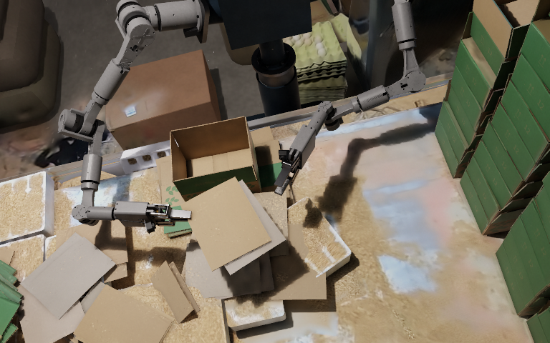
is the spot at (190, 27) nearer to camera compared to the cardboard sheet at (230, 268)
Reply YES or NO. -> NO.
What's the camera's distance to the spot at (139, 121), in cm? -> 249
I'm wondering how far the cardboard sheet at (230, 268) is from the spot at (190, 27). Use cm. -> 75
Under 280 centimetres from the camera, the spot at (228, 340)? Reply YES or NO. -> YES.
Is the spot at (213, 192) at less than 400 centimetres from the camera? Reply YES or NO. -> YES.
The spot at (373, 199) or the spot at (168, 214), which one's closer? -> spot at (168, 214)
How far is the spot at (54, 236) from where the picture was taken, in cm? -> 163
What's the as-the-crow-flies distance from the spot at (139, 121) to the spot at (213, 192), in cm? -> 120
